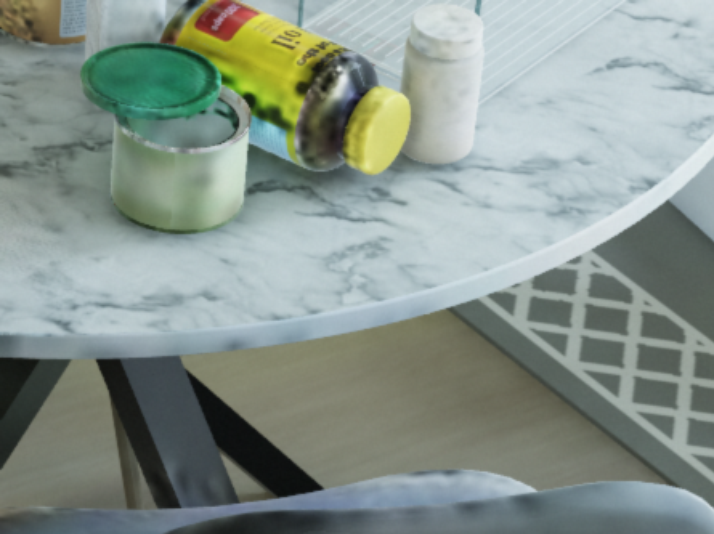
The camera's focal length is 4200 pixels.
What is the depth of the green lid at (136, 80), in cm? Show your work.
Real size ≈ 8.7 cm
Endpoints: (80, 80), (221, 80)
Size in the image = 221 - 80 = 141 px
Distance = focal length · real size / size in the image = 4200 · 8.7 / 141 = 259.1 cm
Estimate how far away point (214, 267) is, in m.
2.583
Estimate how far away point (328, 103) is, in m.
2.631
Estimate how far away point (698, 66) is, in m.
2.842
